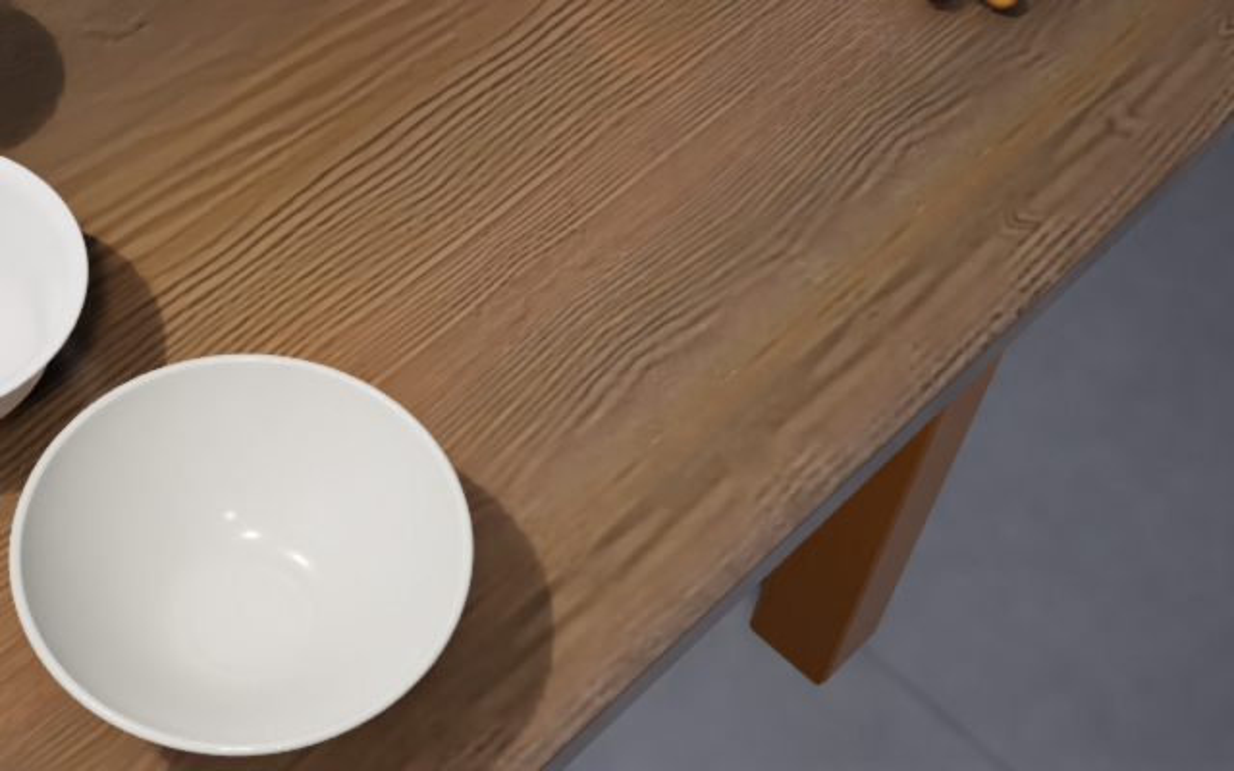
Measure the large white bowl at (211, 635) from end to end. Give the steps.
Physical span ≈ 14.5 cm
Edges: (10, 555), (473, 555)
Span in pixels = 473 − 10 = 463 px
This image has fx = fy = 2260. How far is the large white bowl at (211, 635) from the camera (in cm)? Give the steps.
Depth = focal length × physical span ÷ span in pixels = 2260 × 14.5 ÷ 463 = 70.8 cm
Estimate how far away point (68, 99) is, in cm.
88.2
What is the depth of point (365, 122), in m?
0.894
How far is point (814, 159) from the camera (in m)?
0.911
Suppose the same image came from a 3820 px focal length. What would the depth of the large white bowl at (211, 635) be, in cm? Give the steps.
Depth = focal length × physical span ÷ span in pixels = 3820 × 14.5 ÷ 463 = 119.6 cm
